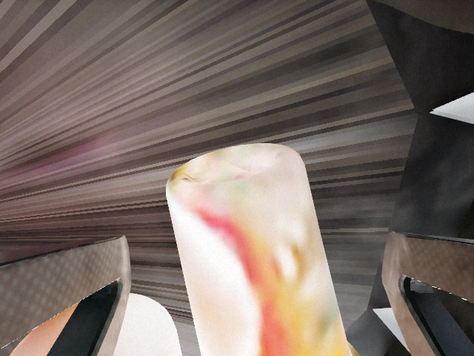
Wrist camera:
what correction lines the end effector up with the point at (248,87)? horizontal and vertical
A) left 0.3 centimeters / down 4.4 centimeters
B) left 0.3 centimeters / up 4.4 centimeters
=> B
What side-to-side motion aligns the claw with the point at (401,339)?
A) right 6.8 centimeters
B) left 6.8 centimeters
=> A
Compute the distance along the gripper's forward axis from the finger tips to the point at (50,62). I need it in cm.
=> 0.8 centimeters
From the wrist camera, does the point at (50,62) show up left or right of the gripper?
A) left
B) right
=> A
how much further does the gripper need to advance to be level with the point at (401,339)
A) 7.0 centimeters
B) 4.4 centimeters
=> B
